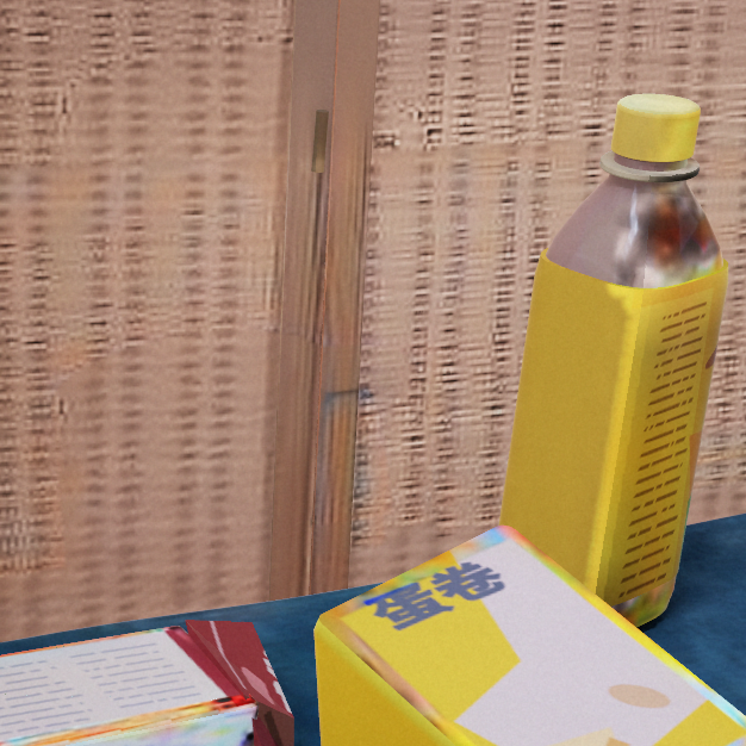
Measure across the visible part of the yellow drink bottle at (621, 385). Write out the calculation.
Real size ≈ 7.0 cm
Endpoints: (522, 368), (707, 400)
Apparent size = sqrt((707 - 522)^2 + (400 - 368)^2) = 188 px
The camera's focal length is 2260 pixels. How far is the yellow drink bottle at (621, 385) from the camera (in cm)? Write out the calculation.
Depth = focal length * real size / apparent size = 2260 * 7.0 / 188 = 84.1 cm
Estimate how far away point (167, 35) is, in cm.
138.2
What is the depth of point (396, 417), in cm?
151.6
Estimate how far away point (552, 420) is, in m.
0.825
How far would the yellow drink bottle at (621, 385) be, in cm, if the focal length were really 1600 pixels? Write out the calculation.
Depth = focal length * real size / apparent size = 1600 * 7.0 / 188 = 59.6 cm
